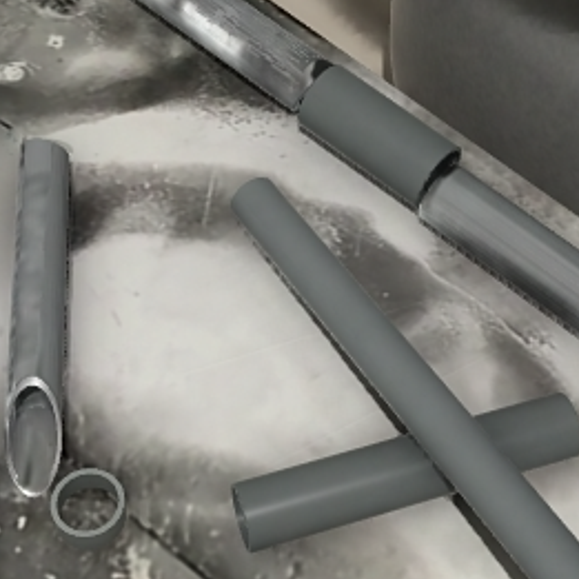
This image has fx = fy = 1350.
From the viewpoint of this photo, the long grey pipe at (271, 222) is 56.2 centimetres away.
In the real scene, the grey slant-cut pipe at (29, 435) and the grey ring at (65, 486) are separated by 3.1 centimetres, point to point.
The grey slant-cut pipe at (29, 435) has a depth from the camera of 53.4 centimetres.
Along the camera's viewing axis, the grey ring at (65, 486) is 51.4 centimetres out.
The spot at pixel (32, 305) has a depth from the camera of 54.1 centimetres.
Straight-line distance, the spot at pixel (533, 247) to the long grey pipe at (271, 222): 10.9 centimetres.
